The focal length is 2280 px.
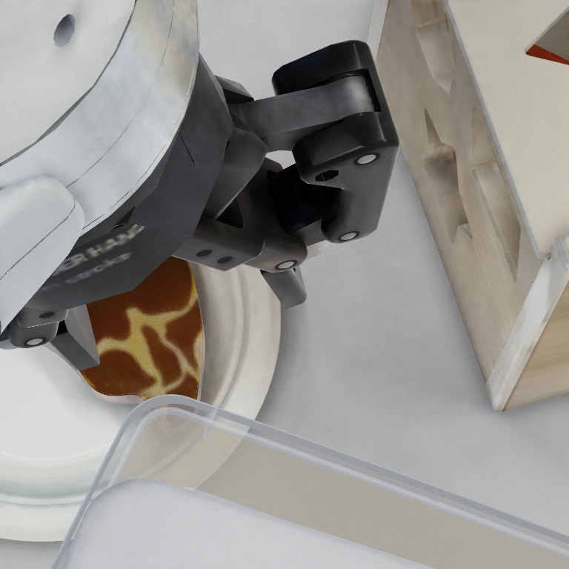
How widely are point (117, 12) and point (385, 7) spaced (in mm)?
379

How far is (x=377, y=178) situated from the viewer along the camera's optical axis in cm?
52.3

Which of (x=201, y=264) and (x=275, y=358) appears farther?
(x=275, y=358)

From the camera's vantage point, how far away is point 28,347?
0.57 meters

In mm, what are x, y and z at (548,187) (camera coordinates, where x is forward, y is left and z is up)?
(647, -75, 27)

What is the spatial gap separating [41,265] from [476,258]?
0.33 meters

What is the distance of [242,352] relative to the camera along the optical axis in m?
0.74

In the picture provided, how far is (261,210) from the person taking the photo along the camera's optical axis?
0.55 meters

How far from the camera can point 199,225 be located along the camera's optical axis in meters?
0.52

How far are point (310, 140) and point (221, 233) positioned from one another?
1.28 inches

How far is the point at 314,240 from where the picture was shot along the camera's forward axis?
0.57 m

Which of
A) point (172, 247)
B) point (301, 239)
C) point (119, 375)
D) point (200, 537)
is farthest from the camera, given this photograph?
point (119, 375)

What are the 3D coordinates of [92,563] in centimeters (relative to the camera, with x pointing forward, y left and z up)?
(59.8, 5.0, -7.3)

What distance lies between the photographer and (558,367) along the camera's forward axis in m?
0.73

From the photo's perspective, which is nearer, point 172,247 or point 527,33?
point 172,247

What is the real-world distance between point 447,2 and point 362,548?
166mm

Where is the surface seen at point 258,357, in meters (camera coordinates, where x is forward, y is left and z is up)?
(0.743, 0.008, -0.024)

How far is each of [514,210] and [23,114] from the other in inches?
12.18

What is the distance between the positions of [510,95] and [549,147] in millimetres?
19

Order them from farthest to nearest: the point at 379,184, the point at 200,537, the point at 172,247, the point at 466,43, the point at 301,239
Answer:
1. the point at 466,43
2. the point at 200,537
3. the point at 301,239
4. the point at 379,184
5. the point at 172,247

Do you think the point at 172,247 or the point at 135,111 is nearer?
the point at 135,111

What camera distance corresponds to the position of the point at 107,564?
1.963 feet

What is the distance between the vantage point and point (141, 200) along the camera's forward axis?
45.0 centimetres
